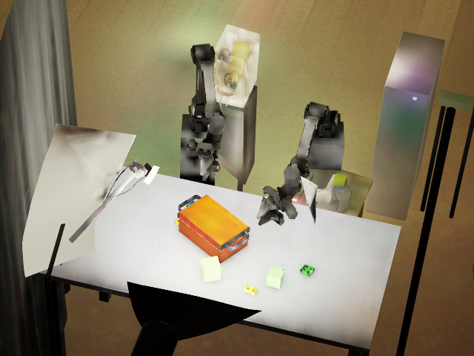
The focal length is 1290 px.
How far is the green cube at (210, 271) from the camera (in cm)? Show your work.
Real span ≈ 8.3 cm
Opposite edges: (209, 257), (212, 281)
Span in the image = √((212 - 209)² + (281 - 257)²) = 24 px
Depth = focal length · real span / span in the image = 1290 · 8.3 / 24 = 446.1 cm
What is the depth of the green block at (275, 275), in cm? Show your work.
Real span ≈ 6.9 cm
Opposite edges: (272, 287), (278, 267)
Span in the image = √((278 - 272)² + (287 - 267)²) = 21 px
Depth = focal length · real span / span in the image = 1290 · 6.9 / 21 = 423.9 cm
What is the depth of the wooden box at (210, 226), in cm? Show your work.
Real span ≈ 27.5 cm
Opposite edges: (180, 203), (240, 249)
Span in the image = √((240 - 180)² + (249 - 203)²) = 76 px
Depth = focal length · real span / span in the image = 1290 · 27.5 / 76 = 466.8 cm
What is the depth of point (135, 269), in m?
4.522
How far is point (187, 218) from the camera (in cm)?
457.7
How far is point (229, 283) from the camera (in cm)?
449.4
